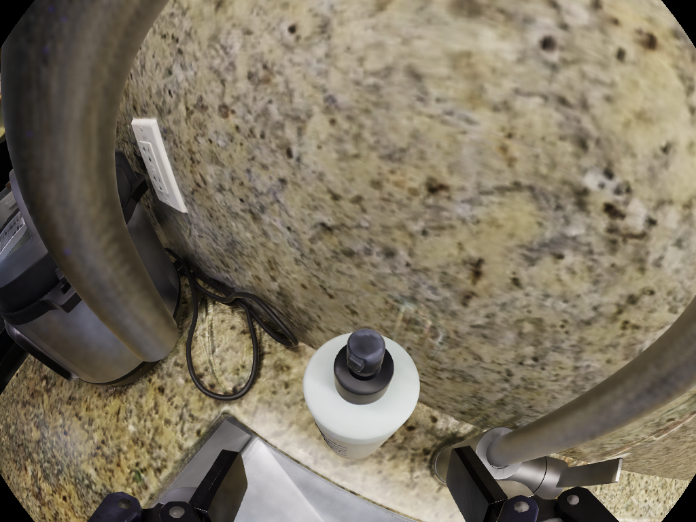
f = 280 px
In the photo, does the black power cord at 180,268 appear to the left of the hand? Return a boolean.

True

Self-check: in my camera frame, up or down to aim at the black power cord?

It has to go up to point at the black power cord.

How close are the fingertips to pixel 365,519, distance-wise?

Pixel 365,519 is 0.350 m away.

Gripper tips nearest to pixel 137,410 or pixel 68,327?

pixel 68,327

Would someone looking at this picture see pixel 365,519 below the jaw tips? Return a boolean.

True.

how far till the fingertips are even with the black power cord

Approximately 0.288 m.

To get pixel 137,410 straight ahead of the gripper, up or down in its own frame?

For pointing at pixel 137,410, the required vertical shift in the tool frame is down.

